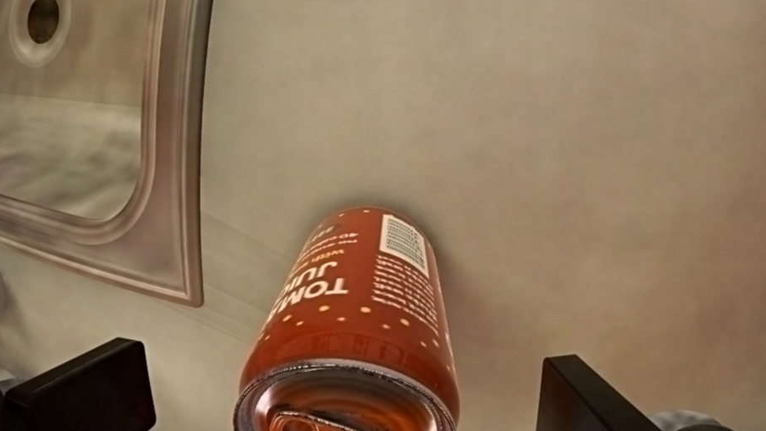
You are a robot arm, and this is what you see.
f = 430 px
The gripper is lined up with pixel (762, 184) once it moves 214 millimetres right and 44 millimetres up.
Your fingertips get to pixel (760, 10) if you move the hand 201 millimetres right, 134 millimetres up and 59 millimetres forward.
Projected onto the approach axis, the distance from the fingertips to pixel (574, 199) comes to 87 millimetres.
Depth aside, aligning with pixel (574, 199) needs a move of 91 millimetres right and 39 millimetres up.
